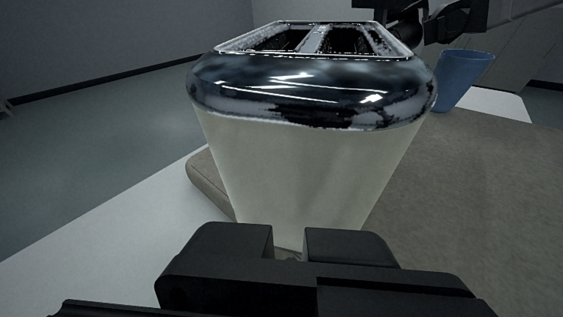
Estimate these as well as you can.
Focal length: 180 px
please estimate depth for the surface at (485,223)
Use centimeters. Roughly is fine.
21 cm.
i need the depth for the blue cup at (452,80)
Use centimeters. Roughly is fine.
34 cm.
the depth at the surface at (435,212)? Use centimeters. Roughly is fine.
22 cm.
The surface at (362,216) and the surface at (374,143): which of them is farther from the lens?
The surface at (362,216).
